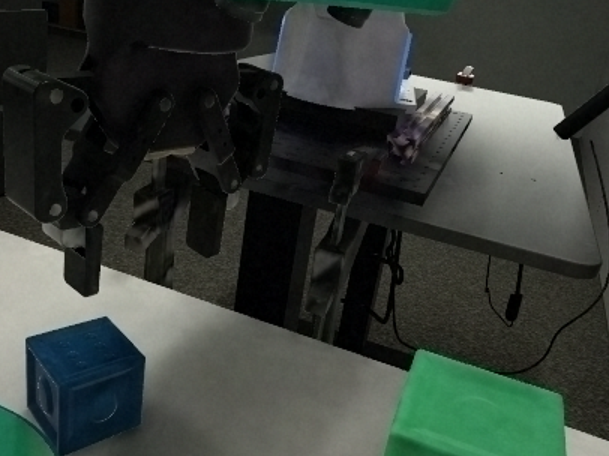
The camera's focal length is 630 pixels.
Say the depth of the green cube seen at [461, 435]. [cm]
20.9 centimetres
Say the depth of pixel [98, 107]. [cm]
26.1 centimetres
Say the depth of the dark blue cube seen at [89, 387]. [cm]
37.3 centimetres
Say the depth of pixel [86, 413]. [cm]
37.9 centimetres
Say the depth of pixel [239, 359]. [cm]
49.6 centimetres
